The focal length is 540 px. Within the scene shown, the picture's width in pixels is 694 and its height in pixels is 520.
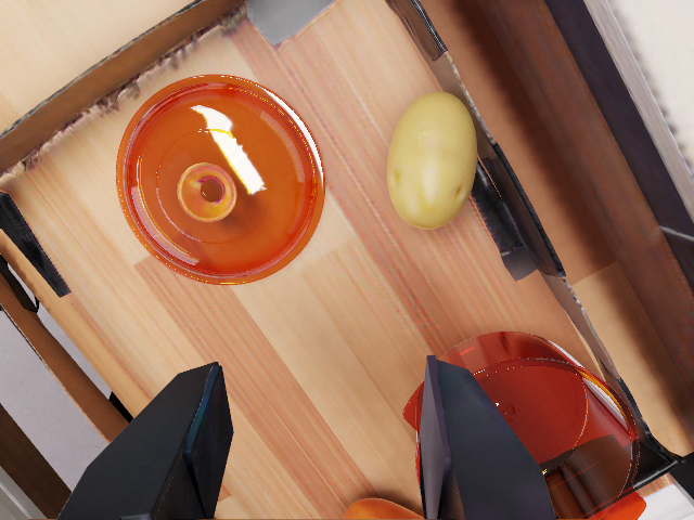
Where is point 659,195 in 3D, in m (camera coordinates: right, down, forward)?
(0.121, -0.025, 0.209)

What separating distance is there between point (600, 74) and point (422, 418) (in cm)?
14.7

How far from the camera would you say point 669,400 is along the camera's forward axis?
0.804 ft

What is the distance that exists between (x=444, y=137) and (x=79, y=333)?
17.9 cm

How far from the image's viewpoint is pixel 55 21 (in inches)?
8.32

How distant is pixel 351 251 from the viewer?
0.231 metres

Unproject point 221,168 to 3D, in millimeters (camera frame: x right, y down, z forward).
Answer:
(-46, -34, 200)

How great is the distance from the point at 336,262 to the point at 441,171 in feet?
0.216

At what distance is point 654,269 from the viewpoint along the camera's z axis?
0.231 meters

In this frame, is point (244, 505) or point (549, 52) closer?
point (549, 52)

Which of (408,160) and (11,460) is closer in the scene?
(408,160)

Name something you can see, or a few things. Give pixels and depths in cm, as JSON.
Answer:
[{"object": "thin wall", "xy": [423, 27], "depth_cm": 19.1}, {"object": "clear orange pot lid", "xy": [242, 207], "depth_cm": 21.1}, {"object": "yellow potato", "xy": [442, 151], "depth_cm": 18.8}]

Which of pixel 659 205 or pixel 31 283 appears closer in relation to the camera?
pixel 659 205

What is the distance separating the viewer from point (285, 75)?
0.215 m

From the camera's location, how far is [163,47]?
0.206 meters

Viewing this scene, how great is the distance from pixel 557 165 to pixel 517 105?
2.9 centimetres

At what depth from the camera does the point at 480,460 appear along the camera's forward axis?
0.094 metres

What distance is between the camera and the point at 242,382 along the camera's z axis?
0.811ft
